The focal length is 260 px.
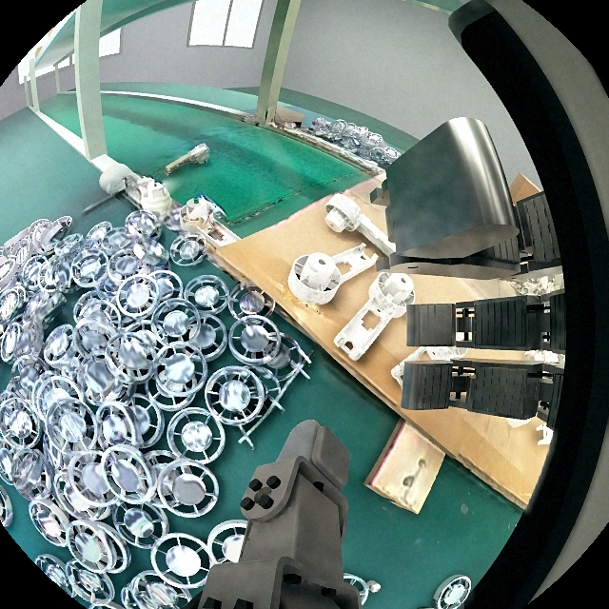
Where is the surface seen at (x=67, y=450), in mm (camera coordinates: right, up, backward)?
(-153, -94, -96)

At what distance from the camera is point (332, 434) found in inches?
3.41

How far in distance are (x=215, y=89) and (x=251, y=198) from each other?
1.151m

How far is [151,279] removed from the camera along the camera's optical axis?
0.621ft

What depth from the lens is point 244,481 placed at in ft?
0.457

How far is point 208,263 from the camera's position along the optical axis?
0.239 m

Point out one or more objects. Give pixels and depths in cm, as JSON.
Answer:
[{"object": "small block", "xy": [404, 453], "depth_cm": 16.0}]

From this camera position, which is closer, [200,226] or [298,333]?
[298,333]

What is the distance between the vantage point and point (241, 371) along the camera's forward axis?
17.1 cm

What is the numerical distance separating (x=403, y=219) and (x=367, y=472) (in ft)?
0.592

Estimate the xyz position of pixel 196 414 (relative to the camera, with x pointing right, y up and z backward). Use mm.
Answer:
(-76, -77, -159)

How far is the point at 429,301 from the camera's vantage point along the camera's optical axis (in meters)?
0.240

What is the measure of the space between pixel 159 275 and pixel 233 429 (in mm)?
154

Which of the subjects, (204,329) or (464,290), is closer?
(204,329)

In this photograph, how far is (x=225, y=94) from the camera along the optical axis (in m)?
0.856

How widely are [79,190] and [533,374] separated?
21.16 inches

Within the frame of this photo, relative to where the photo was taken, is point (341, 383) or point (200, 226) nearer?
point (341, 383)

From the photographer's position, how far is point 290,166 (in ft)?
1.470
